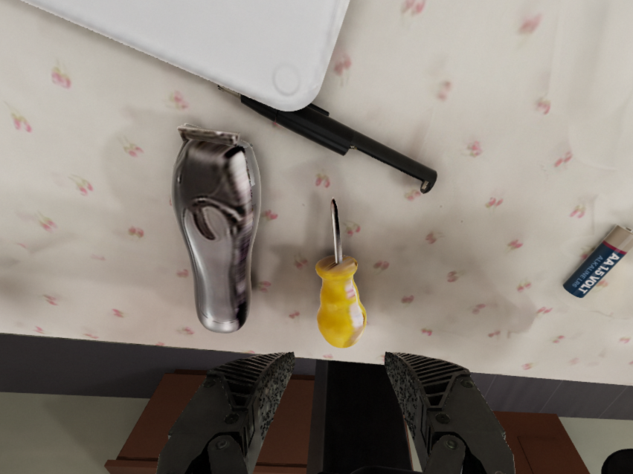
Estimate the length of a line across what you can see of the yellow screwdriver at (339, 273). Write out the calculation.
Actual span ≈ 8.6 cm
Edges: (338, 216), (342, 348)
Apparent span = √((342 - 338)² + (348 - 216)²) = 132 px
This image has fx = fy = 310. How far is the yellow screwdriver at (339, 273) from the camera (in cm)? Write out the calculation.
Depth = focal length · actual span / apparent span = 310 · 8.6 / 132 = 20.2 cm
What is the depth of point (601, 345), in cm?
25.0
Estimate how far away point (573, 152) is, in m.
0.17
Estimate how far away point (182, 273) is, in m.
0.21
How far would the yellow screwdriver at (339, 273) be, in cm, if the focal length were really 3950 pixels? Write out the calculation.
Depth = focal length · actual span / apparent span = 3950 · 8.6 / 132 = 257.3 cm
